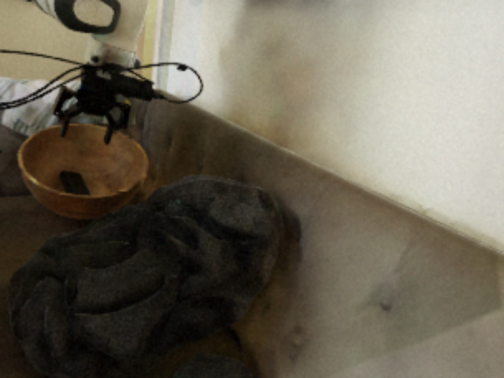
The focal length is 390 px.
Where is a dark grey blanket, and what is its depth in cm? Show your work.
Position in the image: (90, 326)
Edge pixels: (18, 340), (280, 225)
Size in the image = sqrt((280 - 18)^2 + (340 - 225)^2) = 286 px
Actual size ≈ 35.4 cm
Depth = focal length * actual size / size in the image = 390 * 35.4 / 286 = 48.3 cm
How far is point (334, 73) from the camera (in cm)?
72.2
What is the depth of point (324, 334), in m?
0.48
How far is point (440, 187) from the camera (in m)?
0.56
